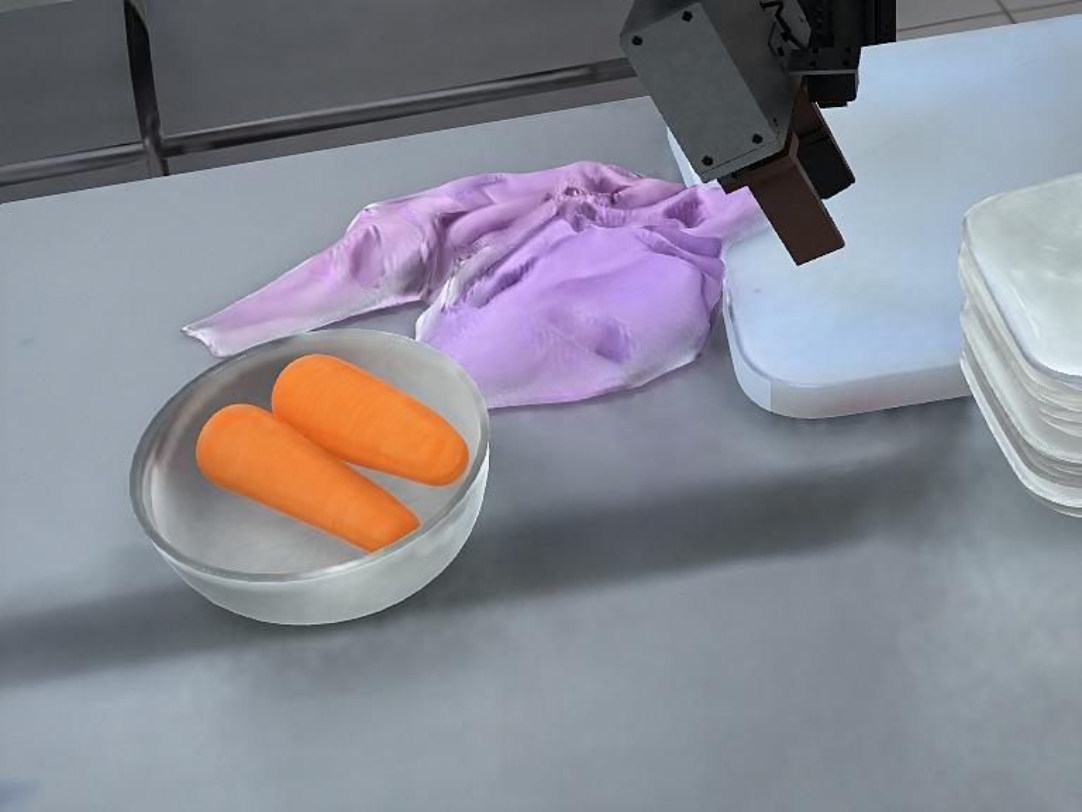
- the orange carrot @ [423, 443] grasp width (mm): 46
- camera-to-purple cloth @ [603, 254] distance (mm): 1163
